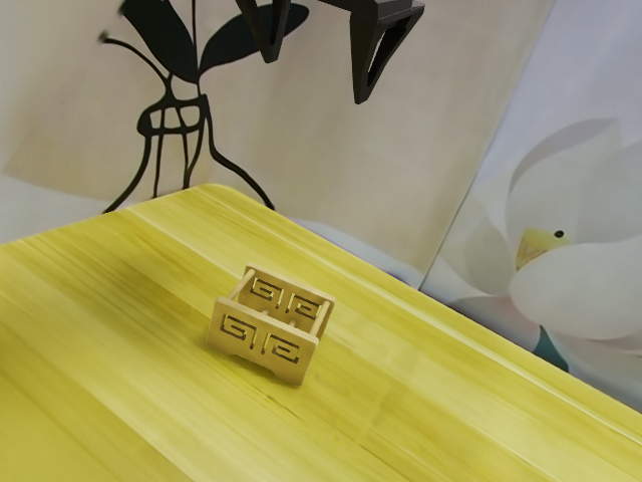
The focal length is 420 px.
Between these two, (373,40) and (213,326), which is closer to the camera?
(373,40)

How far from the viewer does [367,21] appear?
26.7cm

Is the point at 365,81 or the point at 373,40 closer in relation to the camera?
the point at 373,40

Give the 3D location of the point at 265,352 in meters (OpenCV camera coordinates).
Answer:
(-0.053, 0.107, 0.405)

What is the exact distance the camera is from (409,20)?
29.8cm

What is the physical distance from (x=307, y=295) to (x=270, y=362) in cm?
8.0

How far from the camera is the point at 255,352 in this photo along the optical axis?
40.8 cm

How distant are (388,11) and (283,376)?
0.323 meters

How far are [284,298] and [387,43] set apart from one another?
27.0 cm

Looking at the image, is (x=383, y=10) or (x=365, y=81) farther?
(x=365, y=81)

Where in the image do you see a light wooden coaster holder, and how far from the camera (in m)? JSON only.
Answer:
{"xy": [230, 338], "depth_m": 0.409}

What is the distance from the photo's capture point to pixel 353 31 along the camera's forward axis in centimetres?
28.1

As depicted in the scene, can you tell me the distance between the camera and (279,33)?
0.375 meters

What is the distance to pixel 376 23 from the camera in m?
0.267

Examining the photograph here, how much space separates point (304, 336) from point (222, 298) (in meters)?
0.085

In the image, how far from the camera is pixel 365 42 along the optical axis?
281mm

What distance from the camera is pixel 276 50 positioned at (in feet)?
1.253

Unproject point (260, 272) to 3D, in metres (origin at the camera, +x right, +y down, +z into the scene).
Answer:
(-0.065, 0.034, 0.453)
